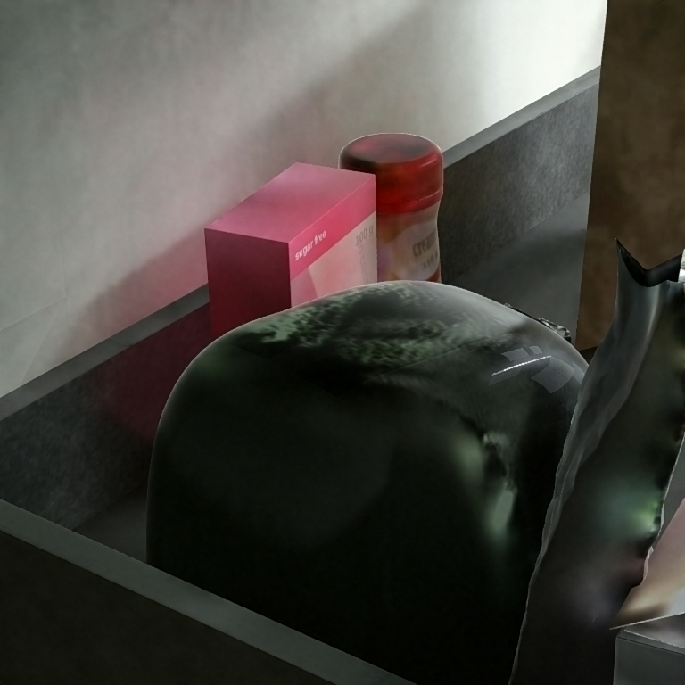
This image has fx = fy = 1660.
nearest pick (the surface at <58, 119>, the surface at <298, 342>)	The surface at <298, 342>.
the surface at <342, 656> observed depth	73.8 centimeters.
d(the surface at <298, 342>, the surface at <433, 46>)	49.0 centimeters.
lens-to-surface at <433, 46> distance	125.2 centimeters.
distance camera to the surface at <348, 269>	106.0 centimeters.
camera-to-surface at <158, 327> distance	104.1 centimeters.
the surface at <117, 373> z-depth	101.5 centimeters.
